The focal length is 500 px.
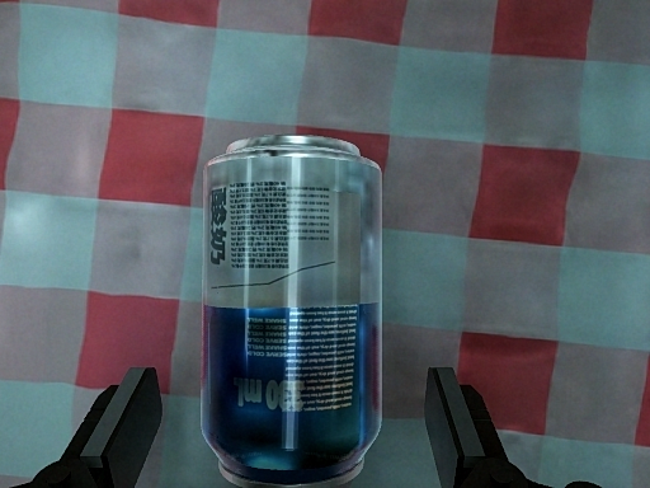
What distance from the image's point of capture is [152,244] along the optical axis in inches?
8.57

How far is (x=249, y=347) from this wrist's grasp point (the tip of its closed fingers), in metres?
0.021

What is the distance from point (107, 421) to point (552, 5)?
232 mm

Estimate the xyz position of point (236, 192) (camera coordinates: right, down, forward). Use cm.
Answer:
(-2.8, -1.6, 15.8)

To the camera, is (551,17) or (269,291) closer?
(269,291)

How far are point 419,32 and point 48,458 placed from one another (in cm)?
24.2

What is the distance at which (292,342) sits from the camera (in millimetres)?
152

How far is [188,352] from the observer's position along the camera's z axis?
0.708 ft

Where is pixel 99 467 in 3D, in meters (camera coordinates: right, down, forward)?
(-0.055, 0.055, 0.123)

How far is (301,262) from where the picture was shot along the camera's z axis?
6.04 inches

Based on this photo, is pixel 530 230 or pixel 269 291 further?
pixel 530 230

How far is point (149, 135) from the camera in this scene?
0.720 feet

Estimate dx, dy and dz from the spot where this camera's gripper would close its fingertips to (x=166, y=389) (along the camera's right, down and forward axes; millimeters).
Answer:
(-57, 18, 49)

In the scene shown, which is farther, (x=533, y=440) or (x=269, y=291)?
(x=533, y=440)

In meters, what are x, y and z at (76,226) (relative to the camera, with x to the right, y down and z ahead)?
(-0.107, -0.007, 0.218)

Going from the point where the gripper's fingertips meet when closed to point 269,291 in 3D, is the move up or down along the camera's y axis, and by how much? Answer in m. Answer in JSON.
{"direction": "up", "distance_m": 0.029}

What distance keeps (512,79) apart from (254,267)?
14.5cm

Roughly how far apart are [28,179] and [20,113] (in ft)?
0.099

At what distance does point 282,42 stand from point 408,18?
0.181 feet

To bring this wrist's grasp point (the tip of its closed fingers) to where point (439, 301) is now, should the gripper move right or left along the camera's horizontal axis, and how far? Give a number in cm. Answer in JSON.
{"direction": "right", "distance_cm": 5.9}

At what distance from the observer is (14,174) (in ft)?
0.707

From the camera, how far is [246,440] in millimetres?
154

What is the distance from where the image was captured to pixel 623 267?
0.216 m

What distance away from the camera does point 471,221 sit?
0.215 m

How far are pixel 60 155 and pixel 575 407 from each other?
24.6cm
